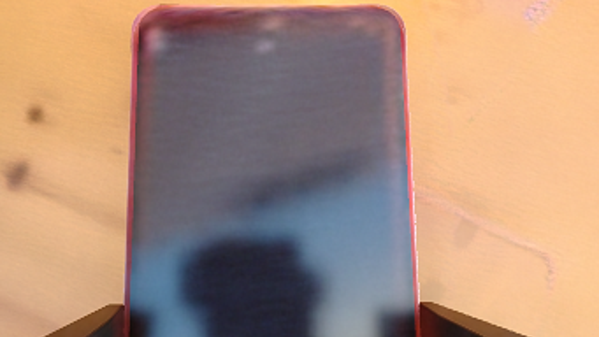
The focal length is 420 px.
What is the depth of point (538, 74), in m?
0.200
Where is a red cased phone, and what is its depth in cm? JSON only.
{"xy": [290, 116], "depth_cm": 11.2}
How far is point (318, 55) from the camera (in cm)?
11.4
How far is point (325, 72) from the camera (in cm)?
11.4
